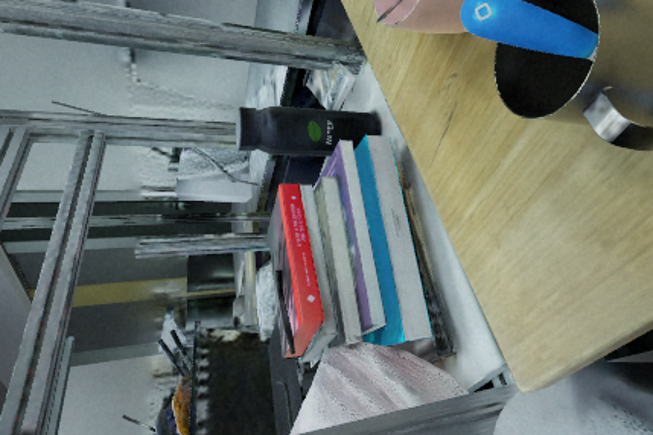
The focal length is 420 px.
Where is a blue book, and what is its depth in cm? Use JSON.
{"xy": [401, 300], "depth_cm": 49.9}
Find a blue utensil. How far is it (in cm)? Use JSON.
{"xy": [545, 26], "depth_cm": 21.6}
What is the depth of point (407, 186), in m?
0.616
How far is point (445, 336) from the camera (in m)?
0.501
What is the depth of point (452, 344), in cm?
49.8
